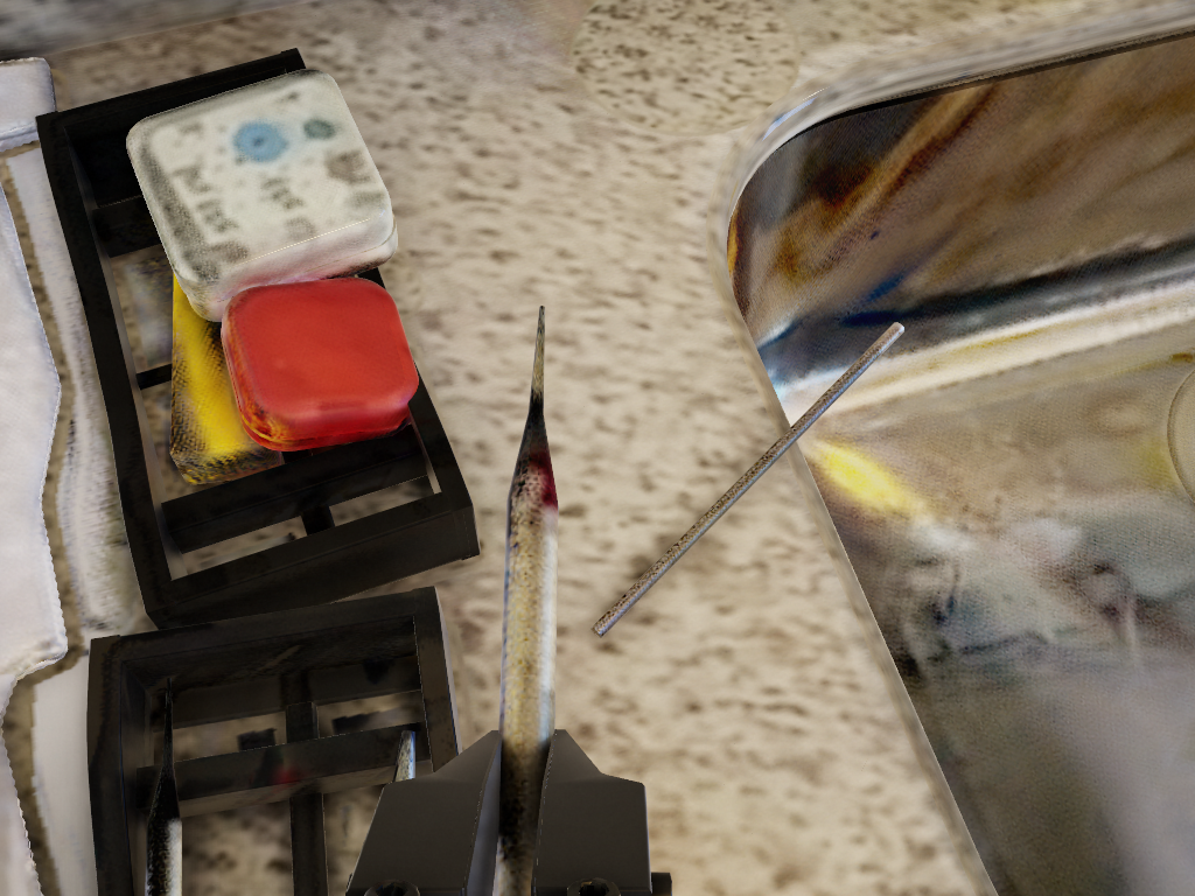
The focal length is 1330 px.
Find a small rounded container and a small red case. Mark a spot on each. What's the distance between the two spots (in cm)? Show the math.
Small rounded container: pixel (320, 214), depth ≈ 36.8 cm
Small red case: pixel (336, 361), depth ≈ 36.0 cm
Difference in the image plane ≈ 4.2 cm
Depth difference = 36.8 - 36.0 = 0.8 cm
Total distance = sqrt(difference in the image plane^2 + depth difference^2) = sqrt(4.2^2 + 0.8^2) = 4.3 cm
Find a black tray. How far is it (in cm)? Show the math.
Pixel: (372, 656)
Edges: (88, 777), (459, 730)
Span in pixels = sqrt((459 - 88)^2 + (777 - 730)^2) = 374 px
Physical span ≈ 8.7 cm
Depth = focal length * physical span / span in pixels = 1330 * 8.7 / 374 = 30.9 cm
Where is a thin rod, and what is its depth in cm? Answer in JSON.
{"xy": [792, 436], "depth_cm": 38.0}
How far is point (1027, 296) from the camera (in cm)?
60.8
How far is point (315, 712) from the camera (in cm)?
34.0
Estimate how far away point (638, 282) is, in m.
0.414
